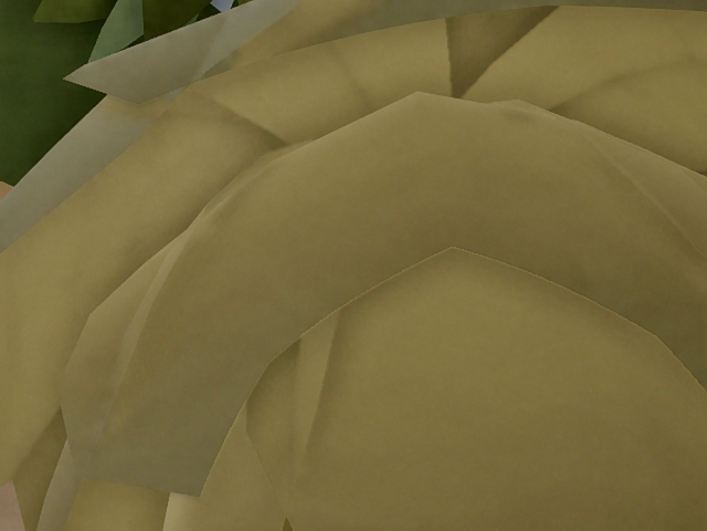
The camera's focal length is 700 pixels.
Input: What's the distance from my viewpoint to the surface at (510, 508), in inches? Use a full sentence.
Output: From the viewpoint of this photo, the surface at (510, 508) is 0.7 inches away.
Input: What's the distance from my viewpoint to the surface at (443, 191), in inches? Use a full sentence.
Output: From the viewpoint of this photo, the surface at (443, 191) is 0.8 inches away.
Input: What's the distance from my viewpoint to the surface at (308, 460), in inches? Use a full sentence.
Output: From the viewpoint of this photo, the surface at (308, 460) is 0.8 inches away.
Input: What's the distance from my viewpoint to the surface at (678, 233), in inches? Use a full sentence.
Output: From the viewpoint of this photo, the surface at (678, 233) is 0.8 inches away.
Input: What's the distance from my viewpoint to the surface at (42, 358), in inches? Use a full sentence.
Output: From the viewpoint of this photo, the surface at (42, 358) is 1.4 inches away.
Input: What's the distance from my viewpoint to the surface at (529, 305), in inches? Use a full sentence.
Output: From the viewpoint of this photo, the surface at (529, 305) is 0.9 inches away.
